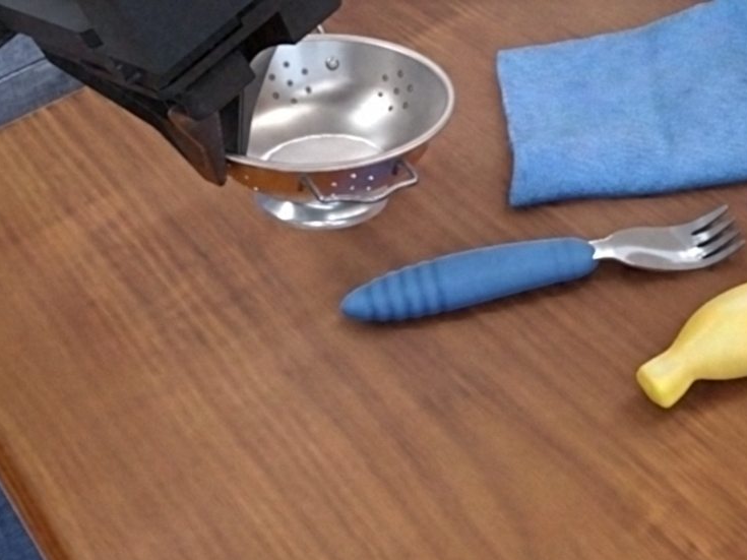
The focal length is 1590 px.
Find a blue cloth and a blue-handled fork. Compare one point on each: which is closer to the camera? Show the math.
Blue cloth: at (718, 107), depth: about 61.5 cm
Blue-handled fork: at (533, 257), depth: about 55.3 cm
Comparison: 55.3 < 61.5
Closer to the camera: blue-handled fork
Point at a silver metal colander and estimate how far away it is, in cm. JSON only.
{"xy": [340, 146], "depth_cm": 58.1}
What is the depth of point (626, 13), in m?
0.69
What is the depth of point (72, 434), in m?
0.54
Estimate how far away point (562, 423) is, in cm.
50.9
